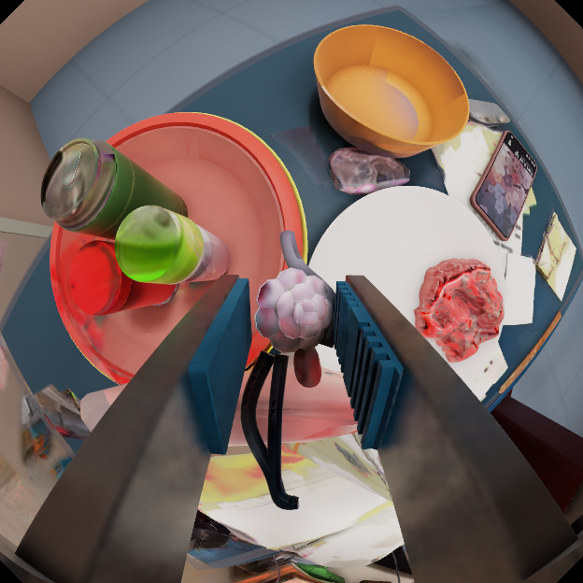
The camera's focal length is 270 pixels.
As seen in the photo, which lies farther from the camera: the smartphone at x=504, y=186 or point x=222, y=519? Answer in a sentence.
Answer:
It would be the smartphone at x=504, y=186.
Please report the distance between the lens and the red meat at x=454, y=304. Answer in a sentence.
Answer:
The camera is 25.0 cm from the red meat at x=454, y=304.
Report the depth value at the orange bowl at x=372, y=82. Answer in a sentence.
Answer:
The depth is 26.2 cm.
